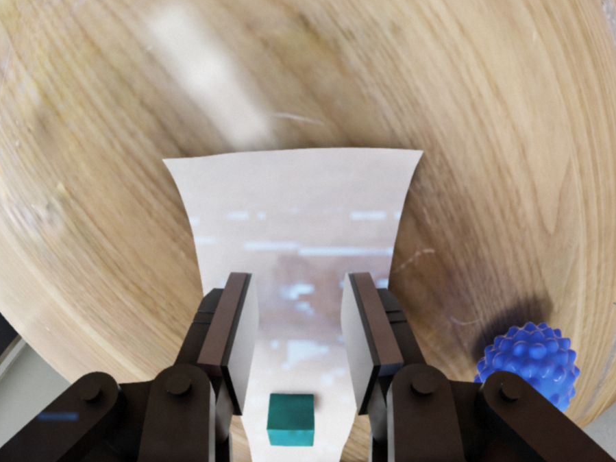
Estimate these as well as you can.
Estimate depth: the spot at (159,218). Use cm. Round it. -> 11 cm
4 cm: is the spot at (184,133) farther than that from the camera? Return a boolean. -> true
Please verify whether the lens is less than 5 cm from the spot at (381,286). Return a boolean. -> false
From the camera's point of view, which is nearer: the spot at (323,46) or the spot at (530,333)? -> the spot at (323,46)
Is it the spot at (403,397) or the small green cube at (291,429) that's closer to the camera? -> the spot at (403,397)
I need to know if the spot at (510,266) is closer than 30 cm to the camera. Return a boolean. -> true
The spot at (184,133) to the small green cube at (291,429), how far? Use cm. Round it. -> 15 cm
